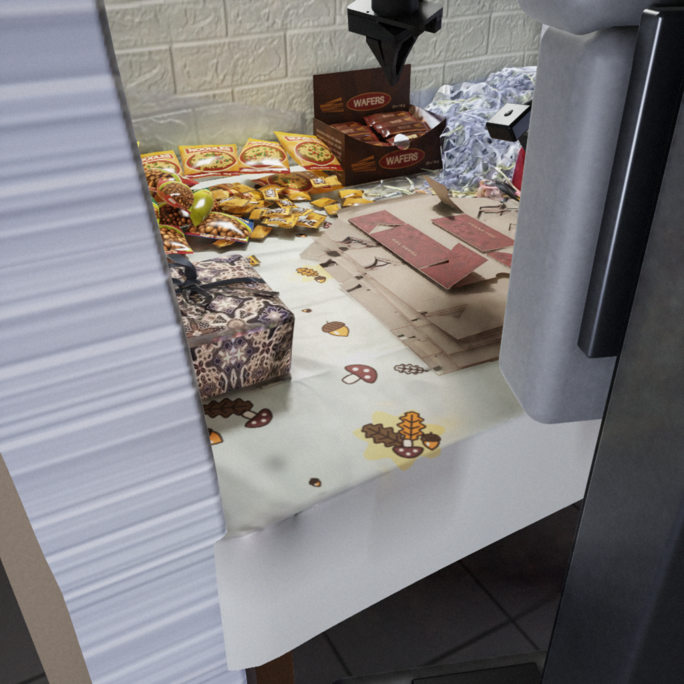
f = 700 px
foreground pick, point (161, 202) vs point (455, 121): point (161, 202)
camera distance the brown wafer packet at (415, 126) minus point (10, 494) (mm): 864
estimated depth of the noodle packet at (254, 161) (mm): 1221
camera-nearest of point (481, 676) and point (501, 77): point (481, 676)
point (678, 603) camera range (mm): 444
estimated depth of point (636, 528) (mm): 451
